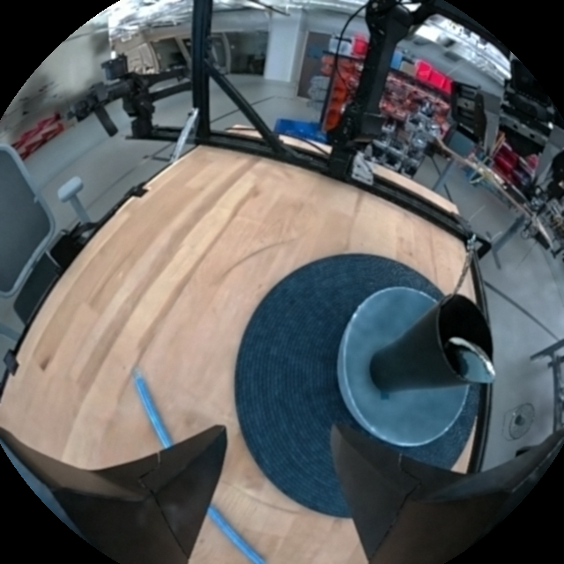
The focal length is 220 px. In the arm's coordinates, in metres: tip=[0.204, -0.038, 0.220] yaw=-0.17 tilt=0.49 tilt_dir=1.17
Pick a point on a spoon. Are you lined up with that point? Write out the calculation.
Spoon: pixel (465, 365)
Where the gripper would land: (263, 418)
Offset right in the picture ≈ 0.127 m
Offset up in the picture ≈ 0.024 m
Picture right, in the arm's axes = (cos(yaw), sin(yaw)) = (cos(-0.17), sin(-0.17)) = (0.986, -0.169)
Picture up, in the arm's axes = (-sin(yaw), cos(yaw)) = (0.169, 0.986)
Move = offset right · picture right + offset up · picture up = 0.127 · (0.986, -0.169) + 0.024 · (0.169, 0.986) = (0.129, 0.002) m
Target = tip + move = (0.204, -0.038) + (0.129, 0.002) = (0.333, -0.036) m
Length of the move = √(0.129² + 0.002²) = 0.129 m
Lined up (within 0.02 m)? 0.129 ≥ 0.02, so no
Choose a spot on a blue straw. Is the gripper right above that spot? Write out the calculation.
Blue straw: pixel (158, 426)
Where the gripper would land: (263, 418)
Offset right in the picture ≈ -0.112 m
Offset up in the picture ≈ -0.024 m
Picture right, in the arm's axes = (cos(yaw), sin(yaw)) = (cos(-0.17), sin(-0.17)) = (0.986, -0.169)
Picture up, in the arm's axes = (-sin(yaw), cos(yaw)) = (0.169, 0.986)
Move = offset right · picture right + offset up · picture up = -0.112 · (0.986, -0.169) + (-0.024) · (0.169, 0.986) = (-0.114, -0.005) m
Target = tip + move = (0.204, -0.038) + (-0.114, -0.005) = (0.090, -0.043) m
Length of the move = √((-0.114)² + (-0.005)²) = 0.114 m
Lined up (within 0.02 m)? 0.114 ≥ 0.02, so no
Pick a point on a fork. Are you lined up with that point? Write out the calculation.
Fork: pixel (464, 273)
Where the gripper would land: (263, 418)
Offset right in the picture ≈ 0.124 m
Offset up in the picture ≈ 0.081 m
Picture right, in the arm's axes = (cos(yaw), sin(yaw)) = (cos(-0.17), sin(-0.17)) = (0.986, -0.169)
Picture up, in the arm's axes = (-sin(yaw), cos(yaw)) = (0.169, 0.986)
Move = offset right · picture right + offset up · picture up = 0.124 · (0.986, -0.169) + 0.081 · (0.169, 0.986) = (0.136, 0.059) m
Target = tip + move = (0.204, -0.038) + (0.136, 0.059) = (0.340, 0.021) m
Length of the move = √(0.136² + 0.059²) = 0.148 m
Lined up (within 0.02 m)? 0.148 ≥ 0.02, so no
